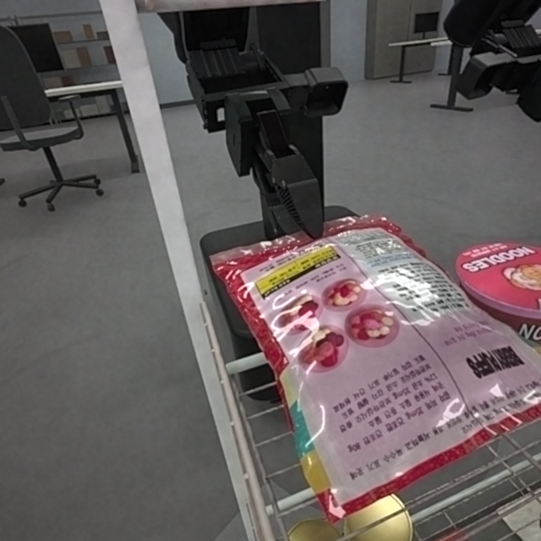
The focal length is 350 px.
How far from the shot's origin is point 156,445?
0.903 m

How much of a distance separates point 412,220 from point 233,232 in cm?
109.9

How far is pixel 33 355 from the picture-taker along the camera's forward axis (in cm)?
124.8

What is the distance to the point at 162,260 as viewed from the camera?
1.758 metres

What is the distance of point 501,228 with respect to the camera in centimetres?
169.5

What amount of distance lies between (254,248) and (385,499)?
350 mm

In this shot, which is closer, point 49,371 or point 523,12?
point 523,12

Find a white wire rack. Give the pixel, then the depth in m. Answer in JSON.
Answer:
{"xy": [152, 133], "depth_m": 0.191}

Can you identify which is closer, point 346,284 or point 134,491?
point 346,284

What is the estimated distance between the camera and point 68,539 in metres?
0.740

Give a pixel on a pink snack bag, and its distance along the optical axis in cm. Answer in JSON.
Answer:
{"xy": [385, 411], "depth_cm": 18.7}

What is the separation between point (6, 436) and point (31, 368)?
269 millimetres

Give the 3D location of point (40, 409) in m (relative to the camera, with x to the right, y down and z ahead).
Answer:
(-0.686, 0.414, 1.040)

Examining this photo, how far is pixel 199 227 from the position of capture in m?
2.061

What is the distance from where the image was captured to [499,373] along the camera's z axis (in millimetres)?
201

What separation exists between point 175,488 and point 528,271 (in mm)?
847

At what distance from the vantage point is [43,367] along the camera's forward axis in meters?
1.192

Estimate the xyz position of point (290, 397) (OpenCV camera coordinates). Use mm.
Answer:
(12, 76, 209)

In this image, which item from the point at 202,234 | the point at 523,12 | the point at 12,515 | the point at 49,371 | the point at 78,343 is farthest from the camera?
the point at 202,234
